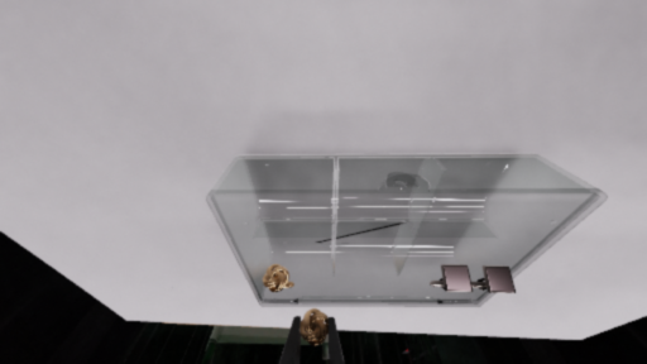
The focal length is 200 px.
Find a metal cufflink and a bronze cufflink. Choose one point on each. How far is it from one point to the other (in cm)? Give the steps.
Metal cufflink: pixel (495, 278), depth ≈ 11.6 cm
Bronze cufflink: pixel (308, 327), depth ≈ 9.6 cm
Offset in the image plane ≈ 10.7 cm
Depth offset = 11.6 - 9.6 = 2.0 cm
Straight-line distance = sqrt(offset in the image plane^2 + depth offset^2) = sqrt(10.7^2 + 2.0^2) = 10.9 cm
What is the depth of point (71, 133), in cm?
12.5
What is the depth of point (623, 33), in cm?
9.3
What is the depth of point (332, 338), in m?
0.090
